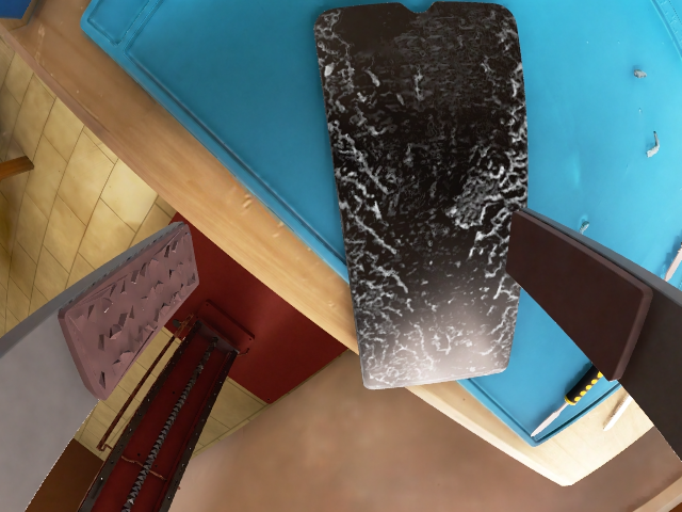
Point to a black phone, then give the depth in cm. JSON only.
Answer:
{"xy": [401, 216], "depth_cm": 12.0}

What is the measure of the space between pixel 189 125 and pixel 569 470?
36.6 centimetres

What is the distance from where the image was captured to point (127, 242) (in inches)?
42.55

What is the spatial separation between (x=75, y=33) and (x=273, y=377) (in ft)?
3.16

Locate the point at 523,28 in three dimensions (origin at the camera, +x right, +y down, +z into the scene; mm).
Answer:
(67, -83, 91)

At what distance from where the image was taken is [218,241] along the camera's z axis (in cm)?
14.3

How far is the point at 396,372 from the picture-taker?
0.489 ft

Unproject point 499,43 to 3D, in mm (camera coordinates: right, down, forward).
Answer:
(56, -75, 93)

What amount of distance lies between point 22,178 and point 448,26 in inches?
68.05

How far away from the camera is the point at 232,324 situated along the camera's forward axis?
2.791ft

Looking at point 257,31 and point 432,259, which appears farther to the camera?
point 432,259

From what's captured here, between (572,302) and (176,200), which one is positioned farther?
(176,200)

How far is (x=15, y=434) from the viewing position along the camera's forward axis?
0.03 meters

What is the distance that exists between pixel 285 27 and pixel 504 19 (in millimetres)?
78

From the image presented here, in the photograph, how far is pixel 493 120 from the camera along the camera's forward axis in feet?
0.34

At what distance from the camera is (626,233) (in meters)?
0.12

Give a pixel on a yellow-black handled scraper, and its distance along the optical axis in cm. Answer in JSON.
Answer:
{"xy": [574, 392], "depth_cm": 15.2}

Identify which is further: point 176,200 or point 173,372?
point 173,372

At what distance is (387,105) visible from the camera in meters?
0.10
